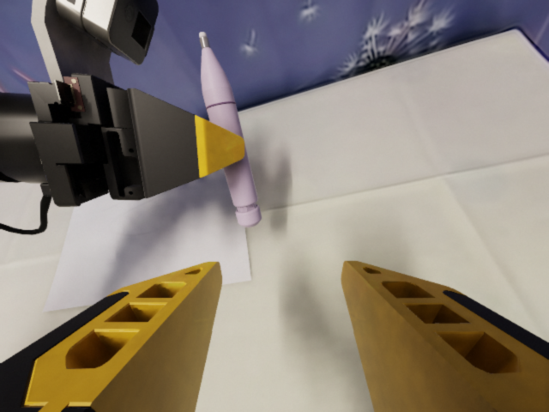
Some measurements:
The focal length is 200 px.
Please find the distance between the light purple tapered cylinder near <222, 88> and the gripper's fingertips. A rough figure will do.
0.12 meters.
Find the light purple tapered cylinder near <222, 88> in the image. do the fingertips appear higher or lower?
In the image, the fingertips appear lower than the light purple tapered cylinder near <222, 88>.
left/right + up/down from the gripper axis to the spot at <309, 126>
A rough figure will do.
To line the gripper up with the spot at <309, 126> in its own frame, it should move 0.05 meters right and 0.04 meters up.
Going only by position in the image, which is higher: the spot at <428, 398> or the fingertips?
In the image, the fingertips appear higher than the spot at <428, 398>.
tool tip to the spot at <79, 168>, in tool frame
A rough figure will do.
Shift 0.11 meters left, 0.04 meters up and 0.04 meters forward.
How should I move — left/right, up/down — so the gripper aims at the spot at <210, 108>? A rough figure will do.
0.05 meters left and 0.07 meters up in the gripper's frame.
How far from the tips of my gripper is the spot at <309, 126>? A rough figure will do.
Something like 0.25 meters.
